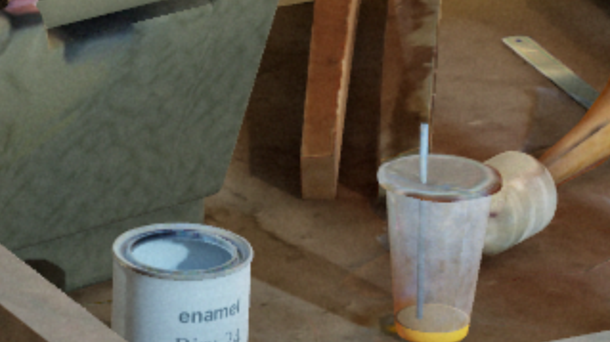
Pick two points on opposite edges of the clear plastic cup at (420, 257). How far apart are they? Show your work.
Physical size ≈ 15.3 cm
Endpoints: (401, 338), (445, 155)
Apparent size = √((445 - 401)² + (338 - 155)²) = 188 px
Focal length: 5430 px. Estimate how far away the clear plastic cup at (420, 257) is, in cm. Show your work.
Depth = focal length · physical size / apparent size = 5430 · 15.3 / 188 = 441.9 cm
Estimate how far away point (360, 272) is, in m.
4.53
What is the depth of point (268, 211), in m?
4.66
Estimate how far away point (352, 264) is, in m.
4.55
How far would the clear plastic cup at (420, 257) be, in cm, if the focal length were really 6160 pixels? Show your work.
Depth = focal length · physical size / apparent size = 6160 · 15.3 / 188 = 501.3 cm
